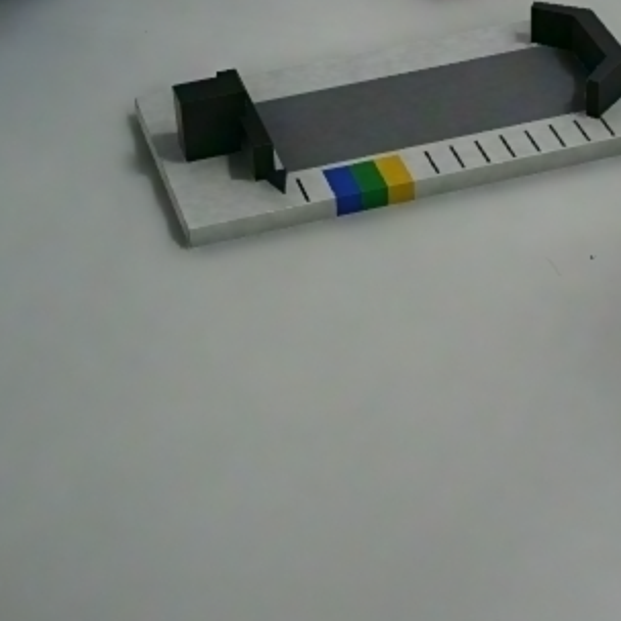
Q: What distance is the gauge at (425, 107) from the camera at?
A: The gauge at (425, 107) has a depth from the camera of 67.9 cm.
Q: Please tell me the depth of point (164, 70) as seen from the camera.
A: The picture puts point (164, 70) at a depth of 72.4 cm.
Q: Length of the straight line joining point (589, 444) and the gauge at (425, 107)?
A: Point (589, 444) and the gauge at (425, 107) sit about 17.0 cm from each other.
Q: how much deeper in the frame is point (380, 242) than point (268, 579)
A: The range offset of point (380, 242) beyond point (268, 579) is 11.3 cm.
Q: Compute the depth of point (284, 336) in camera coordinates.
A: The z-distance from the camera to point (284, 336) is 59.9 cm.
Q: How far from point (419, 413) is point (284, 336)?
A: Point (284, 336) and point (419, 413) are 5.5 cm apart.
